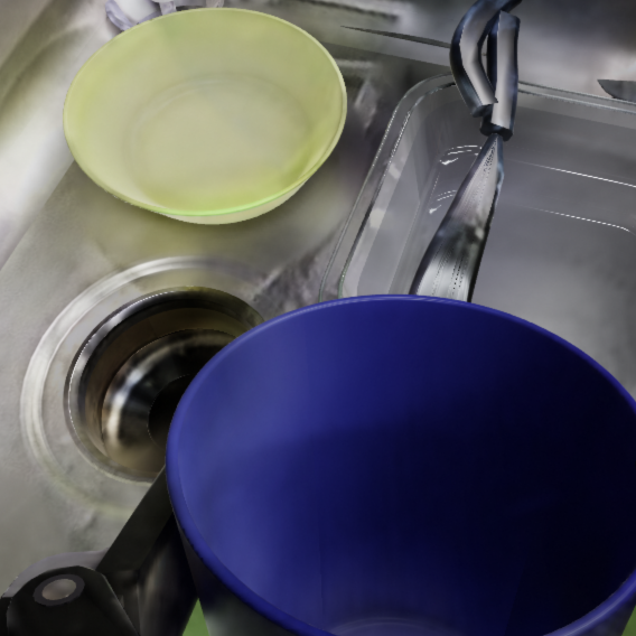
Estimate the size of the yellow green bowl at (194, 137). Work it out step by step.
Real size ≈ 12.7 cm
Edges: (62, 115), (345, 115)
Size in pixels = 345 - 62 = 283 px
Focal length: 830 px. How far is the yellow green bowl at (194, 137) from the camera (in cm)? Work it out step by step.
Distance = focal length · real size / size in pixels = 830 · 12.7 / 283 = 37.2 cm
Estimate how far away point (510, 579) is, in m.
0.19
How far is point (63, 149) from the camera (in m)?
0.41
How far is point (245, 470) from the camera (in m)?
0.16
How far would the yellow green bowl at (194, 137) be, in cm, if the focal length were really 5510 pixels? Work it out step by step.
Distance = focal length · real size / size in pixels = 5510 · 12.7 / 283 = 247.3 cm
